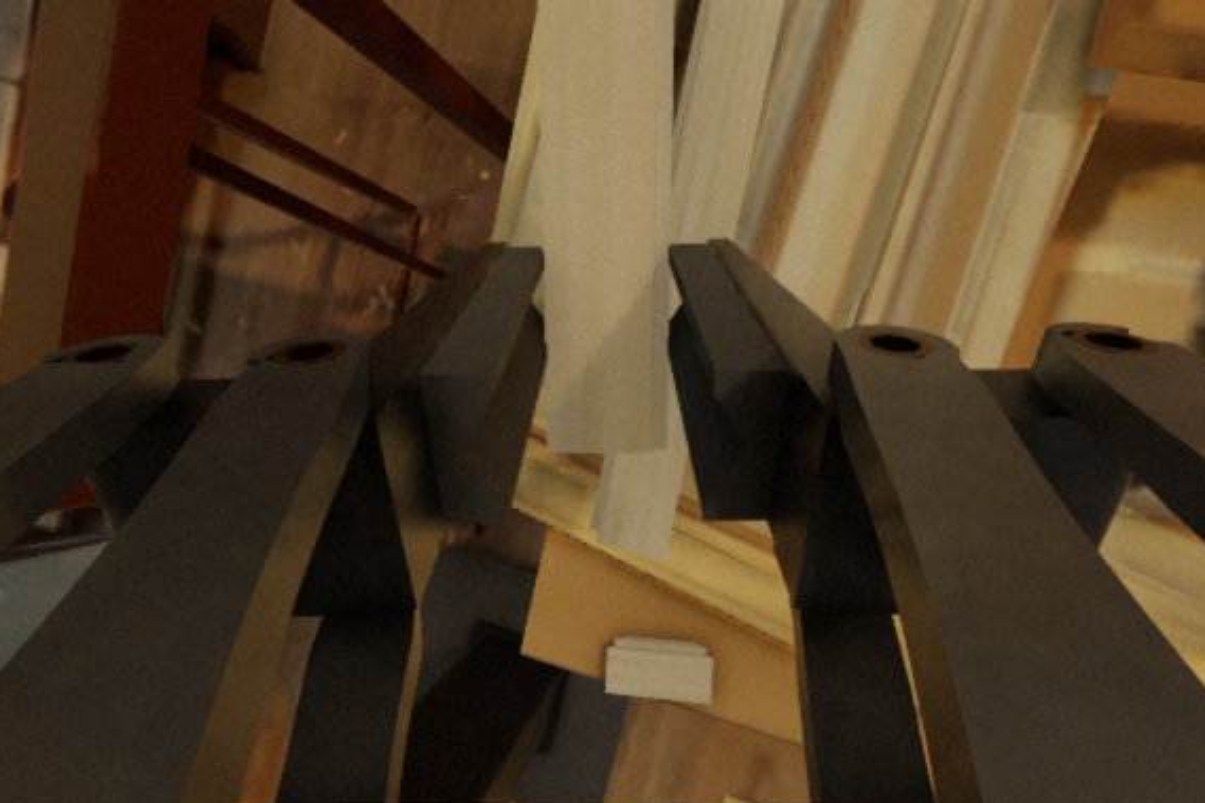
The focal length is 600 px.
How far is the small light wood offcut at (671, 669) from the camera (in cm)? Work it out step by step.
Real span: about 4.8 cm
Opposite edges: (606, 663), (711, 674)
Apparent span = sqrt((711 - 606)^2 + (674 - 663)^2) = 106 px
Depth = focal length * real span / apparent span = 600 * 4.8 / 106 = 27.2 cm
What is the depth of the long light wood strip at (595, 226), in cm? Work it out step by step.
Real span: about 2.4 cm
Opposite edges: (542, 226), (670, 226)
Apparent span = 670 - 542 = 128 px
Depth = focal length * real span / apparent span = 600 * 2.4 / 128 = 11.2 cm
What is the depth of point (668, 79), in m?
0.109
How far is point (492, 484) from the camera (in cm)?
7.0
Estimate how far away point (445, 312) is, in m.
0.079
